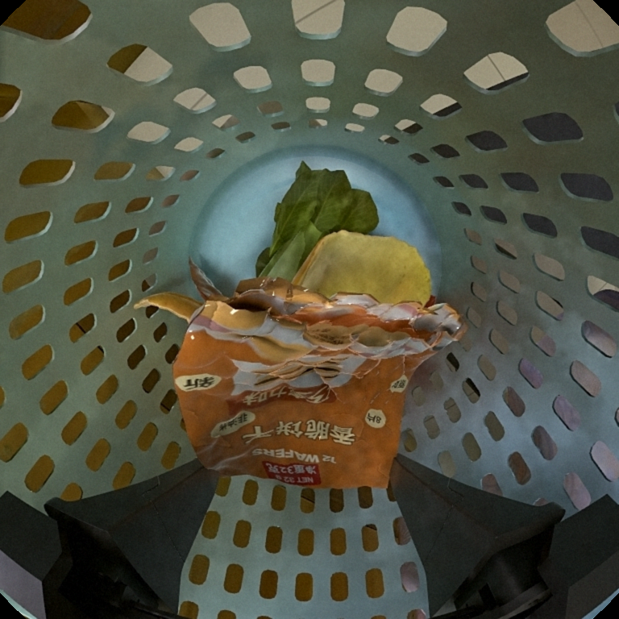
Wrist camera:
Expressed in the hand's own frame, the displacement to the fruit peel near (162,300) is 2.8 in to the left, 2.7 in up and 1.1 in forward.
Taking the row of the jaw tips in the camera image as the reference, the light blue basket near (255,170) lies above it.
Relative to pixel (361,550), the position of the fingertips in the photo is higher.
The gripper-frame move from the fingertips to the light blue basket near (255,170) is 1.5 in to the left, 6.0 in up and 4.1 in forward.
